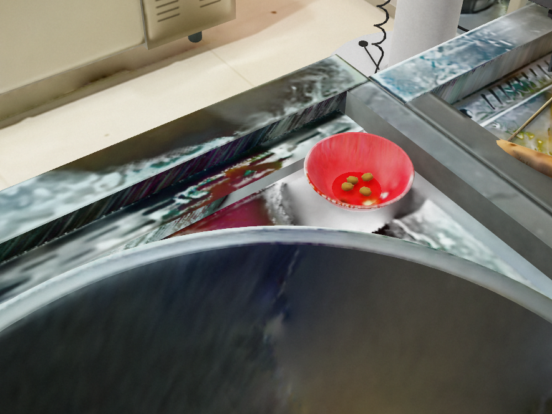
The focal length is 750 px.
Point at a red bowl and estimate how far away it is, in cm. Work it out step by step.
Pixel: (322, 171)
Opposite edges: (304, 172), (414, 172)
Size in pixels = 414 - 304 = 110 px
Physical size ≈ 14.6 cm
Distance = focal length × physical size / size in pixels = 750 × 14.6 / 110 = 99.5 cm
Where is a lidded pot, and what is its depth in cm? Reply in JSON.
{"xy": [470, 4], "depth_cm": 256.8}
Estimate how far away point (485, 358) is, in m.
0.832
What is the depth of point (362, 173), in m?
1.034
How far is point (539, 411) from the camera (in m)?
0.801
